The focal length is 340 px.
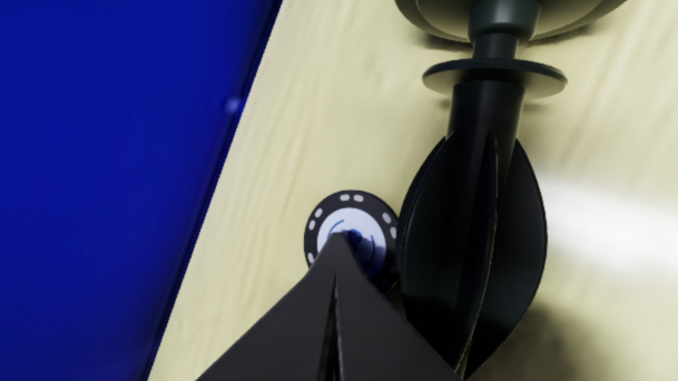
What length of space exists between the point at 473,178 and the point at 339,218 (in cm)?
5.8

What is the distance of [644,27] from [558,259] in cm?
6.4

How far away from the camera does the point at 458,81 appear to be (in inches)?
3.04

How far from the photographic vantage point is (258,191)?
0.479 ft

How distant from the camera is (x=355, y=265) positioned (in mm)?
88

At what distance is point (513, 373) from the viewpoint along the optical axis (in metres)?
0.099

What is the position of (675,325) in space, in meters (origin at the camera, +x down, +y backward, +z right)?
(0.033, -0.083, 0.082)

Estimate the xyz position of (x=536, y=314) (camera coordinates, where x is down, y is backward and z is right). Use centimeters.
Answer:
(3.5, -9.7, 5.6)

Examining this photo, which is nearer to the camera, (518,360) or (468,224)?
(468,224)

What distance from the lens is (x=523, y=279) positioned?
75 mm

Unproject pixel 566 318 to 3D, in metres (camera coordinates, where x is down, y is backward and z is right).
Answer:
(0.035, -0.093, 0.062)

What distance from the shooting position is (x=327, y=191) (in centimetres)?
13.0

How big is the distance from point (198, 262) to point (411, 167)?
0.365ft

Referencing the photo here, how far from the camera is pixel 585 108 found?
0.092m

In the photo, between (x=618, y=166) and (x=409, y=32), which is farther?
(x=409, y=32)

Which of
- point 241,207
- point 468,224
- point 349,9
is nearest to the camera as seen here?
point 468,224

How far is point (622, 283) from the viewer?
87mm

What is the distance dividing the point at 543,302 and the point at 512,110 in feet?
0.188

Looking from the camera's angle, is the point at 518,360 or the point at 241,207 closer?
the point at 518,360

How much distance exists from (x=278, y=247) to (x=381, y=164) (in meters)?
0.055

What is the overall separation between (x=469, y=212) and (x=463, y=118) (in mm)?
21

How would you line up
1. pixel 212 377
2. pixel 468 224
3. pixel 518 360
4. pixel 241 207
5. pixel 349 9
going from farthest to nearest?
1. pixel 241 207
2. pixel 349 9
3. pixel 518 360
4. pixel 468 224
5. pixel 212 377

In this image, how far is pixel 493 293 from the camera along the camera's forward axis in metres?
0.079
